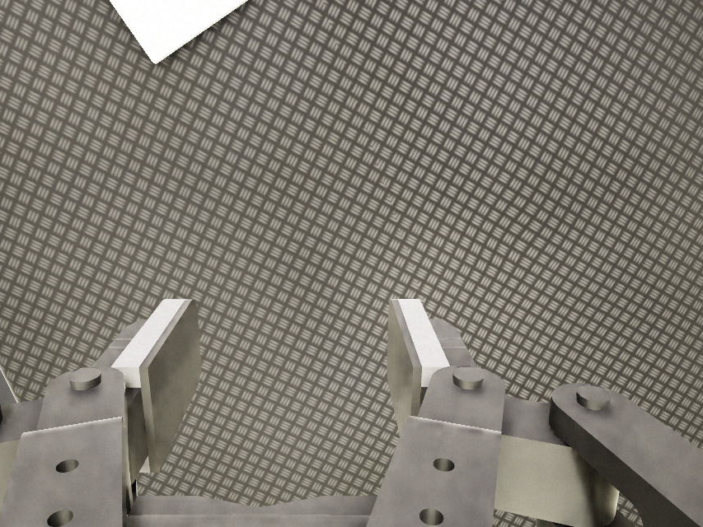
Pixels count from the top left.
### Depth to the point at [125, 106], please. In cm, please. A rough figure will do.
36

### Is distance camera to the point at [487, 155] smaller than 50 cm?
yep

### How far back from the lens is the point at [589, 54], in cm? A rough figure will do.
38

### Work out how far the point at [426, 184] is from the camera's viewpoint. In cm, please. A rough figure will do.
39

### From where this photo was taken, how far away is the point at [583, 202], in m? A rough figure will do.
0.41

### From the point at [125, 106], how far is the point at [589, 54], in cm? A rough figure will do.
29

